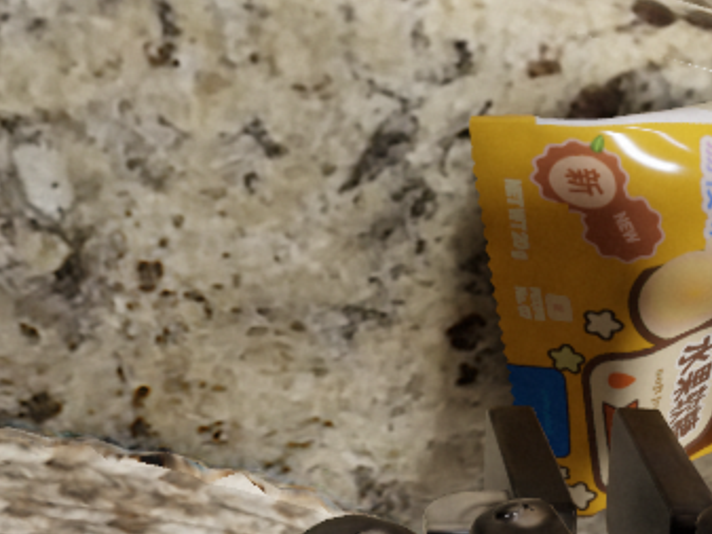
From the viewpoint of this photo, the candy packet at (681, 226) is 0.17 metres away.
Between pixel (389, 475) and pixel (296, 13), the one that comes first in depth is pixel (296, 13).
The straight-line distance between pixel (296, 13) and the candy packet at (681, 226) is 0.07 metres.
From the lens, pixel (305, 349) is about 0.22 metres away.
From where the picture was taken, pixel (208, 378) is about 0.22 metres away.
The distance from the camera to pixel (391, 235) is 0.20 metres.
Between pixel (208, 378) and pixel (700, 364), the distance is 0.10 metres.
